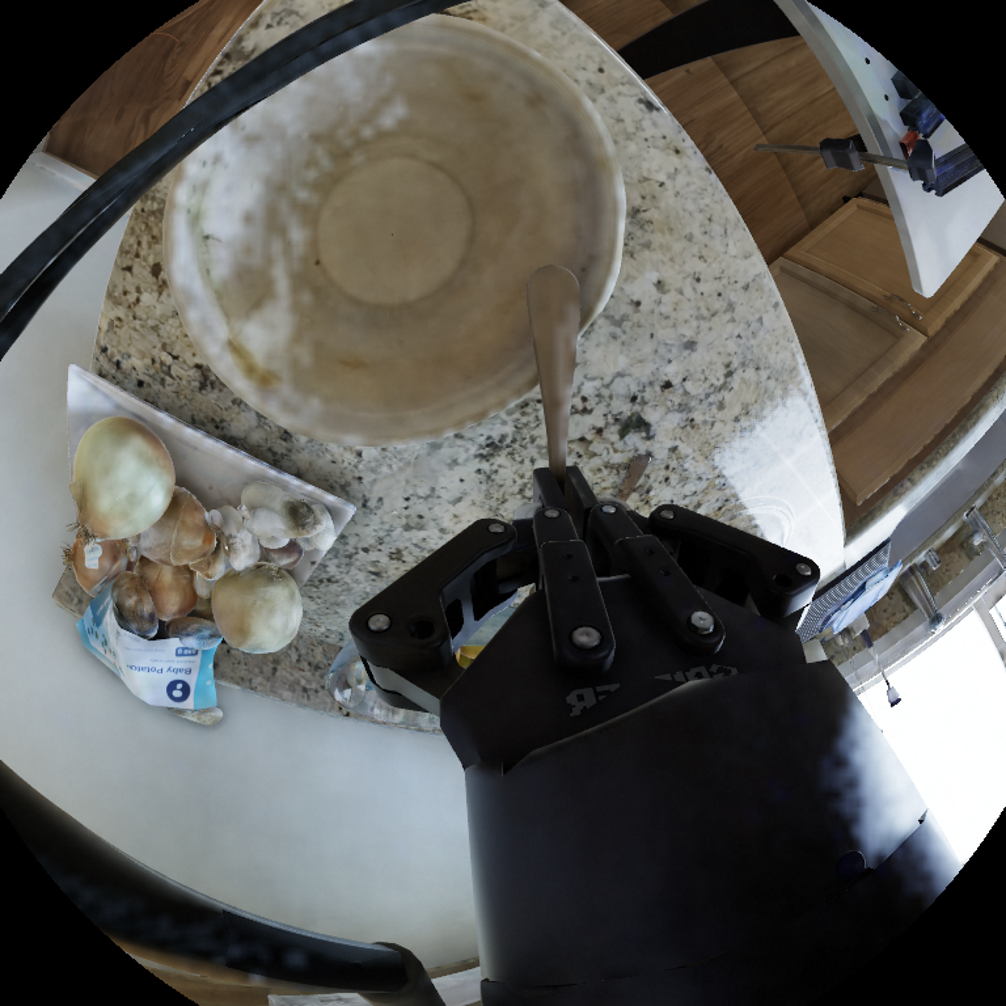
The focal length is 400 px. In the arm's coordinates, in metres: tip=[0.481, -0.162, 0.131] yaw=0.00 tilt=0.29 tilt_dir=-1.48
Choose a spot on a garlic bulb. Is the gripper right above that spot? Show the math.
Garlic bulb: at (269, 514)
Going straight down, the gripper lands at: (515, 363)
Error right in the picture ≈ -0.188 m
Error up in the picture ≈ -0.072 m
Picture right, in the arm's axes = (cos(yaw), sin(yaw)) = (cos(0.00), sin(0.00)) = (1.000, 0.000)
Picture up, in the arm's axes = (-sin(yaw), cos(yaw)) = (0.000, 1.000)
Move = error right × picture right + error up × picture up = -0.188 × (1.000, 0.000) + (-0.072) × (0.000, 1.000) = (-0.188, -0.072) m
Goal = tip + move = (0.481, -0.162) + (-0.188, -0.072) = (0.293, -0.234) m
Distance to move = √((-0.188)² + (-0.072)²) = 0.201 m
Lined up (within 0.02 m)? 0.201 ≥ 0.02, so no
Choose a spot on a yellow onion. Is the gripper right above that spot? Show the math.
Yellow onion: at (273, 608)
Going straight down, the gripper lands at: (515, 363)
Error right in the picture ≈ -0.217 m
Error up in the picture ≈ -0.155 m
Picture right, in the arm's axes = (cos(yaw), sin(yaw)) = (cos(0.00), sin(0.00)) = (1.000, 0.000)
Picture up, in the arm's axes = (-sin(yaw), cos(yaw)) = (0.000, 1.000)
Move = error right × picture right + error up × picture up = -0.217 × (1.000, 0.000) + (-0.155) × (0.000, 1.000) = (-0.217, -0.155) m
Goal = tip + move = (0.481, -0.162) + (-0.217, -0.155) = (0.264, -0.317) m
Distance to move = √((-0.217)² + (-0.155)²) = 0.267 m
Lined up (within 0.02 m)? 0.267 ≥ 0.02, so no
